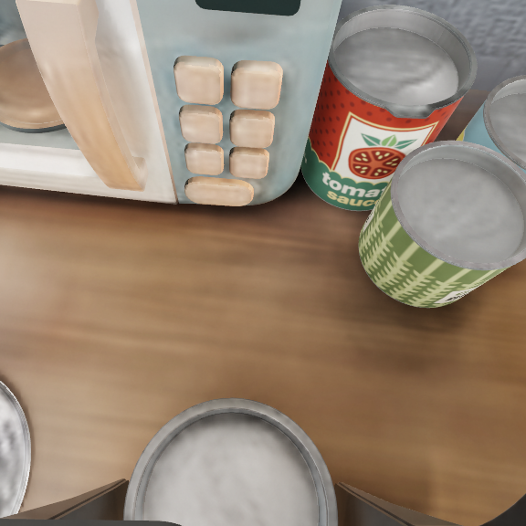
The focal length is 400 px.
1. How much more forward travel do the fingers need to be level with point (415, 72) (millimeters)? Leave out the unit.
91
2. What's the image-vertical offset of point (339, 312) from the gripper's line in the wrist camera (millimeters)? Leave out the unit. Use signs: + is down.
-32
3. From the end effector's own viewpoint, up or down to point at point (415, 72)?
up
4. How far ahead of the fingertips is point (214, 124), measured along the gripper's pointing direction (millimeters)? Leave out the unit.
64
5. Determine the lateral and vertical displacement of the end effector required to align it with point (214, 124) in the gripper's own frame. (Unit: millimeters) Leave out the unit. Count right and down as positive.
(-8, -123)
